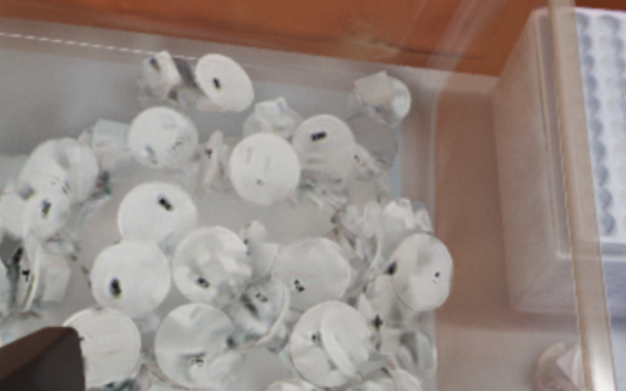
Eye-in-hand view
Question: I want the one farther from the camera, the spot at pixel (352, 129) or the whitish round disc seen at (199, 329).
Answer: The spot at pixel (352, 129).

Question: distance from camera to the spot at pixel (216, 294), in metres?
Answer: About 0.327 m.

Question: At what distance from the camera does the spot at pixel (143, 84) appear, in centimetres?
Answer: About 40.4 cm.

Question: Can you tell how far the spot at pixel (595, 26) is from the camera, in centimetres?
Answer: About 37.2 cm.

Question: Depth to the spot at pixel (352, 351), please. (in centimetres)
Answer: About 31.0 cm.

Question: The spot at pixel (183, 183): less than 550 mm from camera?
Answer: Yes.

